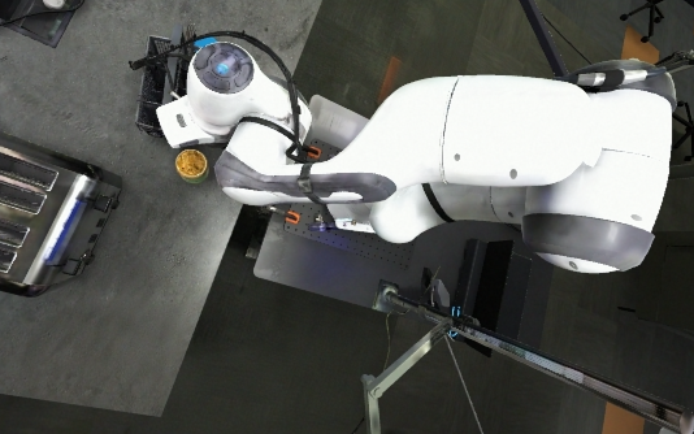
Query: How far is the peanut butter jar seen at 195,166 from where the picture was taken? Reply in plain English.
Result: I'd estimate 72.8 centimeters.
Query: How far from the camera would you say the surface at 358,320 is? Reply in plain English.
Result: Roughly 207.6 centimeters from the viewpoint.
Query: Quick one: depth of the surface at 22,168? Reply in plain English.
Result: About 63.3 centimeters from the camera.
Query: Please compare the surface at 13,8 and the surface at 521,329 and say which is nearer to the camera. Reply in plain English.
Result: The surface at 13,8 is closest.
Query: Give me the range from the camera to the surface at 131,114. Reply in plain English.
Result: I'd say 76.3 centimeters.
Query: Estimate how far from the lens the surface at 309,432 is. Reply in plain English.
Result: Close to 193.1 centimeters.
